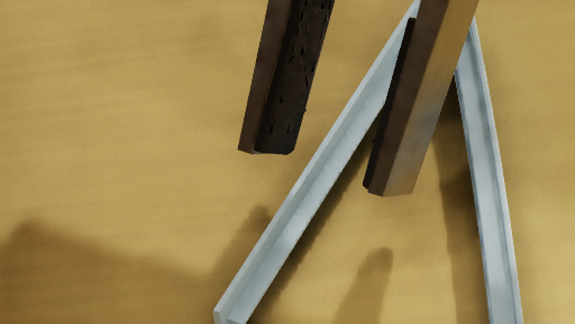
Tell me the distance from the viewpoint to the spot at 23,295.
A: 23.0 centimetres
B: 100.9 centimetres
C: 48.1 centimetres
-> C
How far into the scene is the light blue bag clip located at 283,243, counting from the camera?
A: 47.6 centimetres
B: 99.7 centimetres
-> A
Range to the spot at 344,47?
A: 37.7 centimetres
B: 53.5 centimetres
-> B
How far away from the viewer does the spot at 235,161 sit?
A: 50.8 centimetres
B: 110.0 centimetres
C: 238.0 centimetres
-> A
Estimate the camera's range to the spot at 271,225.
A: 102.9 centimetres
B: 224.1 centimetres
C: 47.3 centimetres
D: 488.0 centimetres
-> C
Determine the distance from the light blue bag clip located at 283,243 to the spot at 328,203.
A: 0.3 centimetres
B: 1.2 centimetres
C: 0.6 centimetres
D: 2.5 centimetres
-> D
I need the actual distance from the spot at 235,161 to the spot at 271,225, not the on-screen one.
A: 1.1 centimetres
B: 0.6 centimetres
C: 4.0 centimetres
D: 2.1 centimetres
-> C
Let me know the depth of the spot at 537,160.
A: 23.1 centimetres
B: 50.1 centimetres
-> B
